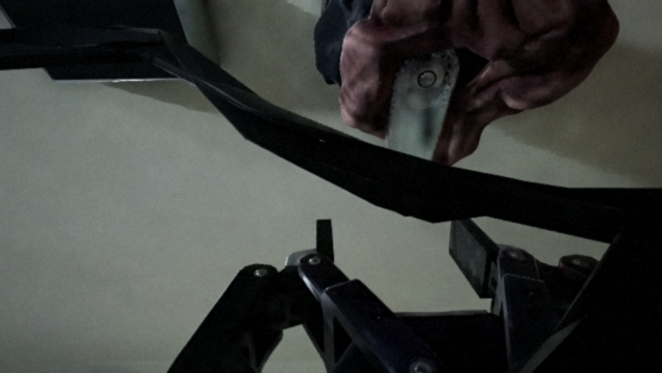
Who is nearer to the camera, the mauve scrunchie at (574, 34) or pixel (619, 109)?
The mauve scrunchie at (574, 34) is closer to the camera.
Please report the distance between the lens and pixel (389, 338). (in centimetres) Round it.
Close to 8 cm.
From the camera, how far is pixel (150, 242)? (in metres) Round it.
The depth is 0.36 m.
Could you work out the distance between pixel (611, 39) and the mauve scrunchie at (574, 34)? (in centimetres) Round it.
I'd say 2 cm.
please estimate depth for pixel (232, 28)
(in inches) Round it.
The camera is 7 in from pixel (232, 28).
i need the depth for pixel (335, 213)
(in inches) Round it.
12 in.
